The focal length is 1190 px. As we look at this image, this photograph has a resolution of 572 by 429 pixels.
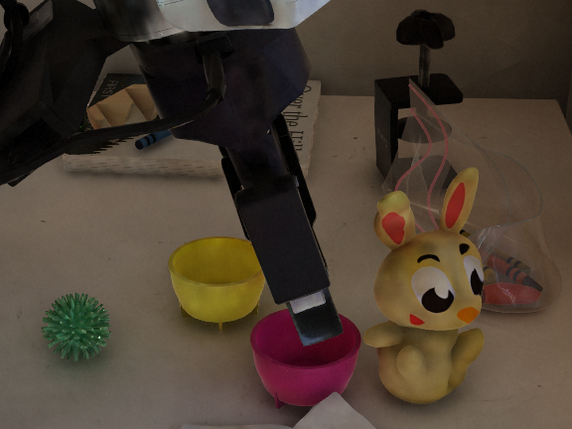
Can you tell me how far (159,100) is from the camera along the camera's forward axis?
539 millimetres

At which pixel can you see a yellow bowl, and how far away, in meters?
[210, 293], 0.685 meters

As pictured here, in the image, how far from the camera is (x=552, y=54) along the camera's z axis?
0.996 meters

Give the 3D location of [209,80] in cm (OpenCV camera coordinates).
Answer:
(-3.1, -5.4, 48.4)

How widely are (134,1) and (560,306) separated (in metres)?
0.359

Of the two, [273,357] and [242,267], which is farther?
[242,267]

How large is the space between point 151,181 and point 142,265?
0.397 feet

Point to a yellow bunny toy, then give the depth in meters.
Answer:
(413, 344), 0.617 meters

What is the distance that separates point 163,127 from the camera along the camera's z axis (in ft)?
1.485

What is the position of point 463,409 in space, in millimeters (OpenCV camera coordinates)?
(95, 105, 638)

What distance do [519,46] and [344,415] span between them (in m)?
0.480

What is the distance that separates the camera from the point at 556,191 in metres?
0.864

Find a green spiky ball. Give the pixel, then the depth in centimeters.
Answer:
(86, 327), 66.2 centimeters

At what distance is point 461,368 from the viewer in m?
0.633

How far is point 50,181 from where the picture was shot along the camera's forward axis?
87.6 centimetres

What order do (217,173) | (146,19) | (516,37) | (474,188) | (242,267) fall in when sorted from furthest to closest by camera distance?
1. (516,37)
2. (217,173)
3. (242,267)
4. (474,188)
5. (146,19)

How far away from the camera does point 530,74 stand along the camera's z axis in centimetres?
100.6

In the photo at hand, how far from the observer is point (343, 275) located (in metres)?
0.760

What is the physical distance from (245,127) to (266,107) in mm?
13

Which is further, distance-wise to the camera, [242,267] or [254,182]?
[242,267]
